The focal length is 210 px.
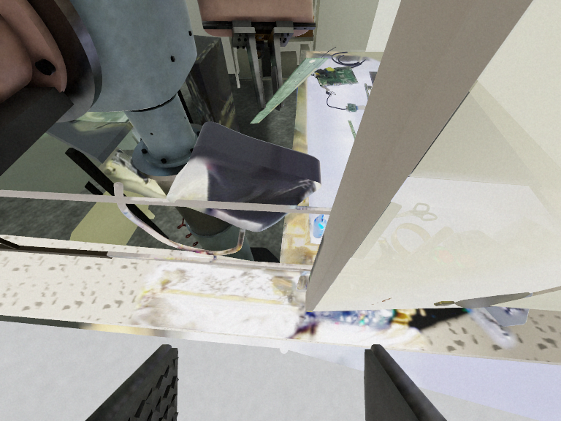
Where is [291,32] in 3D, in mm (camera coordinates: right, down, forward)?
(14, -234, 271)

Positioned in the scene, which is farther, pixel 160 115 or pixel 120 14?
pixel 160 115

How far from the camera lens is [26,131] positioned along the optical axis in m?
0.162

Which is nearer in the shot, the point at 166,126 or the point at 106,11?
the point at 106,11

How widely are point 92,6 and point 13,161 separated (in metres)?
0.153

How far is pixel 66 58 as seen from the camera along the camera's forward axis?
0.174 metres

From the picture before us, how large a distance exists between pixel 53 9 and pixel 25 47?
39 mm

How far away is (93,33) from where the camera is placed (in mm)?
198

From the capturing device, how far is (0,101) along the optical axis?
158 mm

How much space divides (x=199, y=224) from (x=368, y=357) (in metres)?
0.607

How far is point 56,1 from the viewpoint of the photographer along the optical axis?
0.147m

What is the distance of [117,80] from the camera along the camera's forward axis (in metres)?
0.240

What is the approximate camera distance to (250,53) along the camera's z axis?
27.2cm

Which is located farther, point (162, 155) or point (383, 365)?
point (162, 155)

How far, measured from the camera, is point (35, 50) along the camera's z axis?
0.527 ft

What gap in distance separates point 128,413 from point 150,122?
429 millimetres

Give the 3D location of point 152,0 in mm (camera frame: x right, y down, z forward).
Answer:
(-150, -246, 241)
